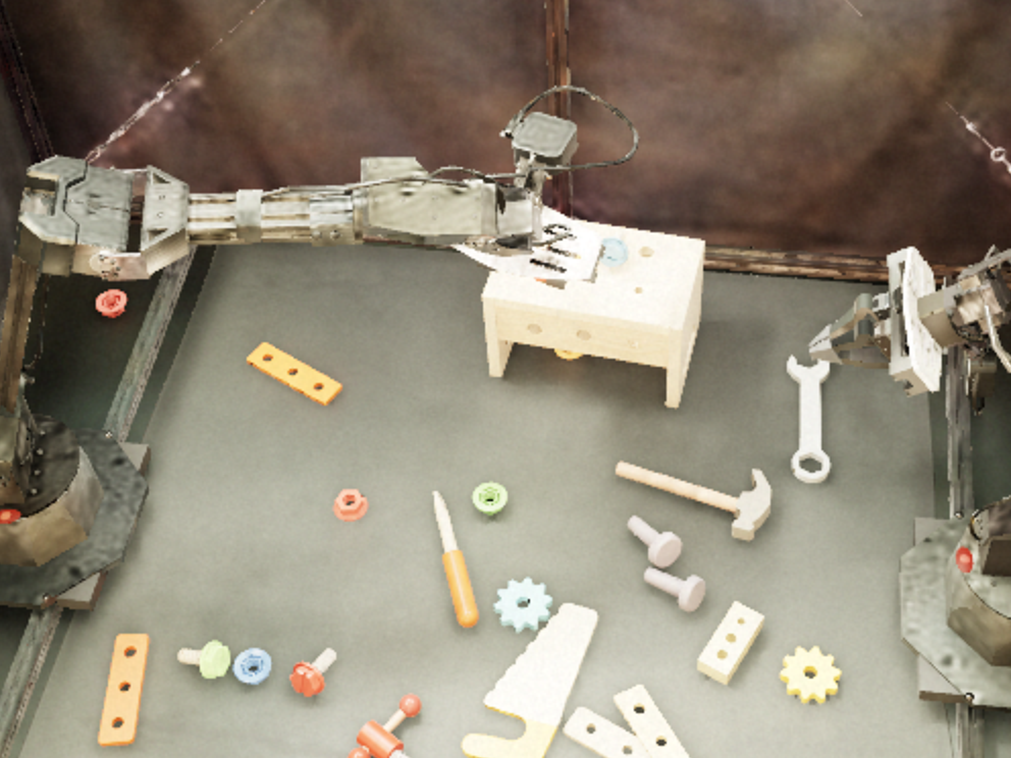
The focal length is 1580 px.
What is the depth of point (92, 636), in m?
1.487
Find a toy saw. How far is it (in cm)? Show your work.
Location: (545, 673)
Edge pixels: (506, 672), (566, 700)
Span in pixels = sqrt((566 - 506)**2 + (700 - 672)**2) = 66 px
Real span ~ 6.1 cm
Depth = focal length * real span / span in pixels = 1580 * 6.1 / 66 = 146.0 cm
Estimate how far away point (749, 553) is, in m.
1.528
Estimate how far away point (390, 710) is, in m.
1.427
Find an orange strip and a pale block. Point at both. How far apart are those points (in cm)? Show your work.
Orange strip: pixel (117, 699), depth ~ 143.4 cm
Pale block: pixel (730, 648), depth ~ 143.8 cm
Offset in the image plane ~ 55.9 cm
Depth offset = 143.8 - 143.4 = 0.4 cm
Total distance = sqrt(offset in the image plane**2 + depth offset**2) = sqrt(55.9**2 + 0.4**2) = 55.9 cm
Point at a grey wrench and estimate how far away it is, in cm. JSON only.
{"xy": [814, 420], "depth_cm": 162.3}
